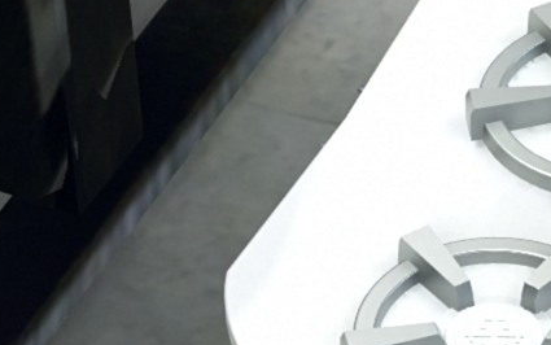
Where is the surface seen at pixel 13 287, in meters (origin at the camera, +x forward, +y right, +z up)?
(2.590, -0.166, -0.073)

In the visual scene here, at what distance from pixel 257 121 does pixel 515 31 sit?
2.140ft

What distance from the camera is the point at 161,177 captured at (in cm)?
269.1

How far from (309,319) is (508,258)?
10.3cm

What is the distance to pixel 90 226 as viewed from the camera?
2631 mm

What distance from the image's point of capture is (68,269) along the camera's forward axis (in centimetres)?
260.1

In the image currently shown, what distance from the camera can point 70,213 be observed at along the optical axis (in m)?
2.640

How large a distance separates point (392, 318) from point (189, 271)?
2.286 ft

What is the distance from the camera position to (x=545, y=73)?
6.827 ft

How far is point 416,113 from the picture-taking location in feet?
6.776

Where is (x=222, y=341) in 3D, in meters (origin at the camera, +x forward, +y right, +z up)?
(2.587, -0.034, -0.107)

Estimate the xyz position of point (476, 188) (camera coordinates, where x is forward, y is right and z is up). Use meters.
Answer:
(2.020, 0.100, -0.008)

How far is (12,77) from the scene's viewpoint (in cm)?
258.1

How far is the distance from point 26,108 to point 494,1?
541 millimetres

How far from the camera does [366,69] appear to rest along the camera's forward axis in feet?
9.129

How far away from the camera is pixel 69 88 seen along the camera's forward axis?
2572 millimetres
